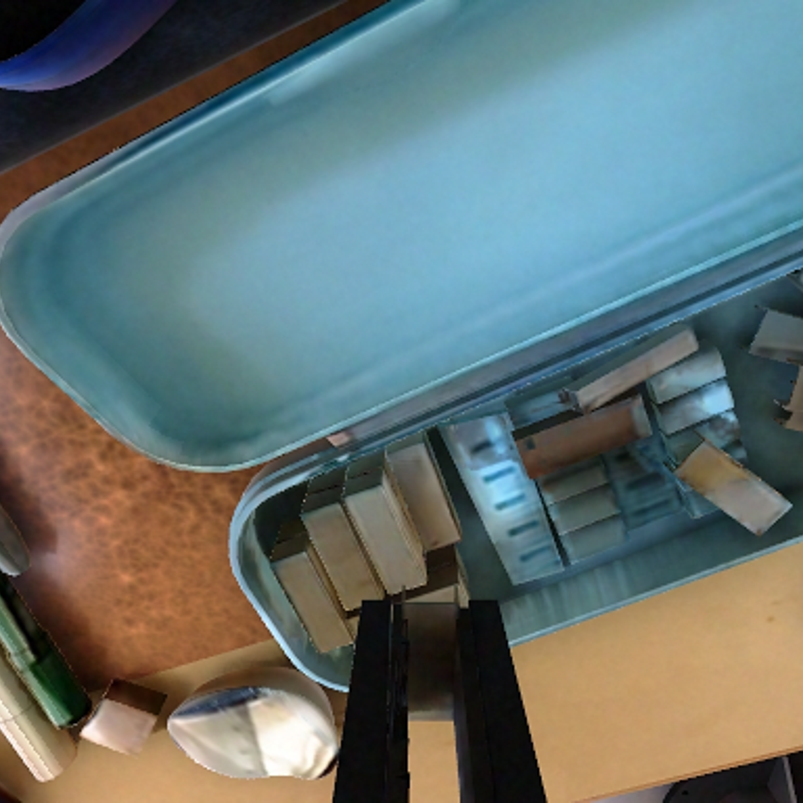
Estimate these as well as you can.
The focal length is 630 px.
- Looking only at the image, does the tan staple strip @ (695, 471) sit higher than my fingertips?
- yes
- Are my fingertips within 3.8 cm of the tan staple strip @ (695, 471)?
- no
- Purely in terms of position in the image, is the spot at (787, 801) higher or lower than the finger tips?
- lower
